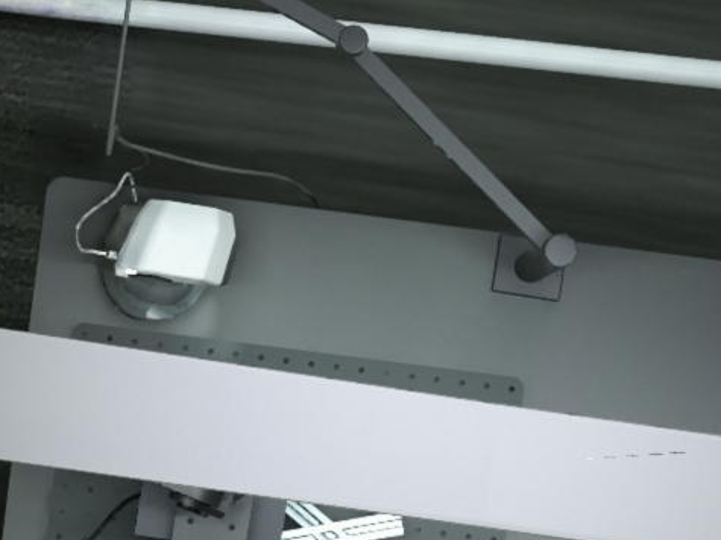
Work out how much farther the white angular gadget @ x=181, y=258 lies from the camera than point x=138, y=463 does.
Approximately 169 cm
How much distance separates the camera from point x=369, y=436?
Approximately 272 cm
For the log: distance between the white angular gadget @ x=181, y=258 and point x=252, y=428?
Approximately 169 cm
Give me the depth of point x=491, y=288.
Approximately 463 cm
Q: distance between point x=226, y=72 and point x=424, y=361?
Approximately 98 cm
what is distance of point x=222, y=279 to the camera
Approximately 445 cm
